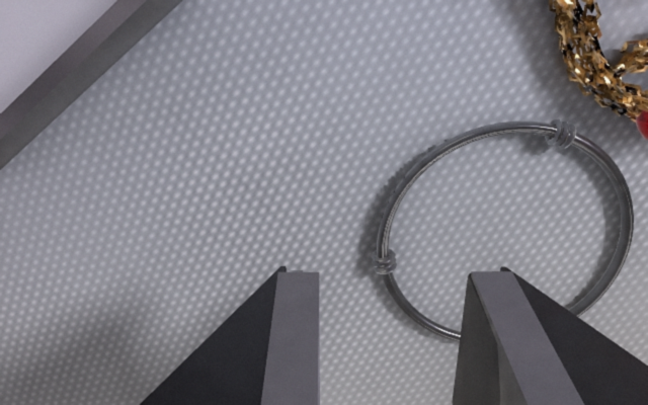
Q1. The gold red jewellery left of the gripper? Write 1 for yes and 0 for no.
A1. 0

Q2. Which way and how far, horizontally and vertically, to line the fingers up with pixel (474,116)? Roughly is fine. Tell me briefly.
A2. Adjust 1 inch to the right and 1 inch up.

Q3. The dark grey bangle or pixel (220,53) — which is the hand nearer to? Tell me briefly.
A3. That's the dark grey bangle.

